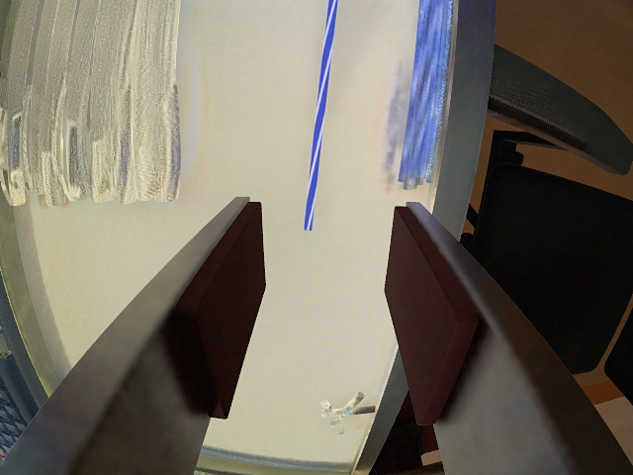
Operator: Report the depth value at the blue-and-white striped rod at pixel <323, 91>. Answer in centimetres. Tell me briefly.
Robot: The blue-and-white striped rod at pixel <323, 91> is at a depth of 9.8 cm.
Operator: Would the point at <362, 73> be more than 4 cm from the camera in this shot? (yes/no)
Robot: Yes
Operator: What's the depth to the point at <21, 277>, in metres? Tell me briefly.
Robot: The camera sees the point at <21, 277> at a depth of 0.126 m.
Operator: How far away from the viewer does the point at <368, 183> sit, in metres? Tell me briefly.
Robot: Relative to the camera, the point at <368, 183> sits at a depth of 0.111 m.
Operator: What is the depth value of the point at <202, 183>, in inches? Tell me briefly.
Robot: Along the camera's viewing axis, the point at <202, 183> is 4.4 in out.
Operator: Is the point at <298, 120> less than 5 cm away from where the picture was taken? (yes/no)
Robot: No
